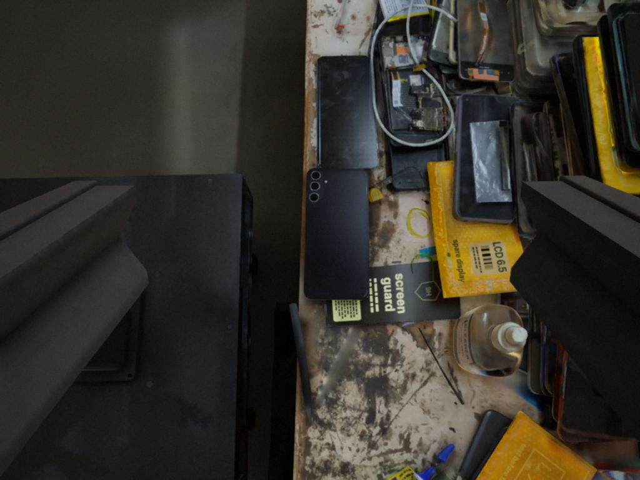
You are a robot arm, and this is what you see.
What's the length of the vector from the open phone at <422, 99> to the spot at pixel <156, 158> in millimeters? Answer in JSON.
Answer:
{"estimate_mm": 982}
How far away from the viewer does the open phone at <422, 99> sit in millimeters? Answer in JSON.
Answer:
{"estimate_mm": 617}
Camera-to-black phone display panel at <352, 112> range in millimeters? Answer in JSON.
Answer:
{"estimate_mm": 626}
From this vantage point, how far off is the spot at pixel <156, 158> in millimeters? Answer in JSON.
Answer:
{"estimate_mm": 1410}
